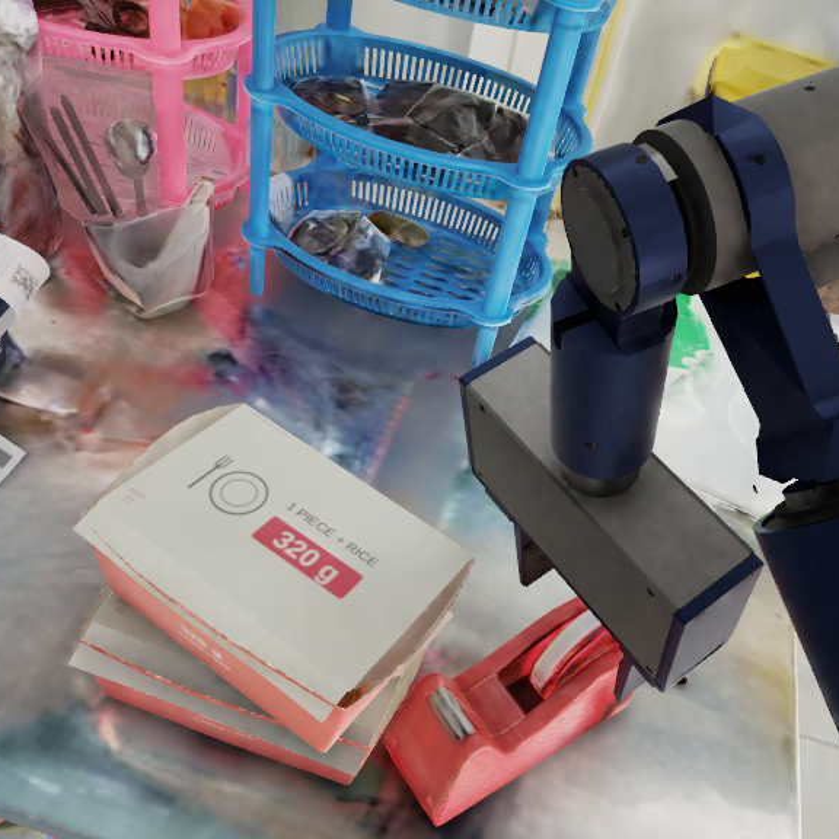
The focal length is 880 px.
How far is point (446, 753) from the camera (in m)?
0.479
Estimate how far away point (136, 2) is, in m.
0.776
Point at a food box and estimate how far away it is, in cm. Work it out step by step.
Location: (316, 580)
Endpoints: (141, 453), (409, 665)
Size in the image = sqrt((409 - 141)^2 + (665 - 453)^2) = 342 px
Real size: about 19.2 cm
Distance from the camera = focal length * real size / size in the image = 880 * 19.2 / 342 = 49.4 cm
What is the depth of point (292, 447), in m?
0.514
